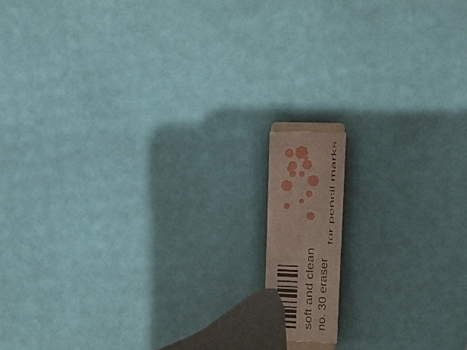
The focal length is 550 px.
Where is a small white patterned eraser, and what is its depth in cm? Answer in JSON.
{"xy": [299, 167], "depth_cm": 11.7}
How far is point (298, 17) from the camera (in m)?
0.123
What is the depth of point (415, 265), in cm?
12.6
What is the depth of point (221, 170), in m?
0.129
